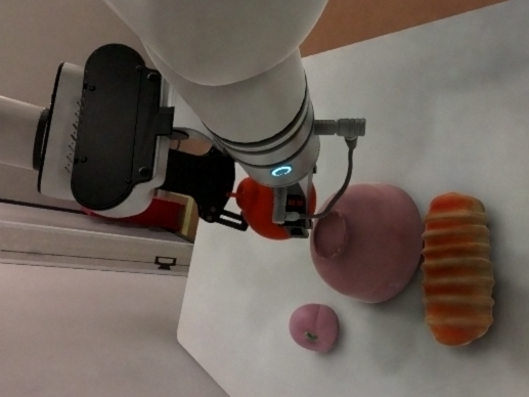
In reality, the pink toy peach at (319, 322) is 6.6 centimeters wide.
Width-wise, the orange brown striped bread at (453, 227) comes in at 6.4 centimeters.
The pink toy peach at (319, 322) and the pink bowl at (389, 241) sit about 15.2 centimeters from each other.
